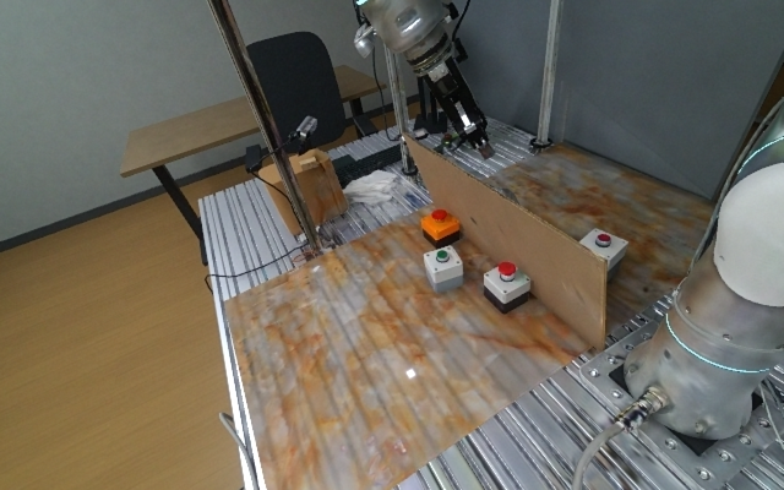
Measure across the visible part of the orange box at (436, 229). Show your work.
Actual size ≈ 10.6 cm
Endpoints: (424, 236), (458, 219)
Size in the image = √((458 - 424)² + (236 - 219)²) = 38 px
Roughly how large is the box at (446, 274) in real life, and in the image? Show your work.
Actual size ≈ 9.9 cm
Endpoints: (438, 250), (451, 289)
Size in the image = √((451 - 438)² + (289 - 250)²) = 41 px
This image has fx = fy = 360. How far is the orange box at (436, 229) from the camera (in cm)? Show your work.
Distance from the camera = focal length · actual size / size in the image = 360 · 10.6 / 38 = 100.4 cm
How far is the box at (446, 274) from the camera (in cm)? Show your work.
Distance from the camera = focal length · actual size / size in the image = 360 · 9.9 / 41 = 86.9 cm
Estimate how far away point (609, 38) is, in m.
0.995
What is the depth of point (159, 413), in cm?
158.0
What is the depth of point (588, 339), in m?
0.689
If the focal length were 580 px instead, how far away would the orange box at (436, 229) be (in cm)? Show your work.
Distance from the camera = focal length · actual size / size in the image = 580 · 10.6 / 38 = 161.8 cm
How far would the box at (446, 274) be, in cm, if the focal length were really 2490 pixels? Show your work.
Distance from the camera = focal length · actual size / size in the image = 2490 · 9.9 / 41 = 601.2 cm
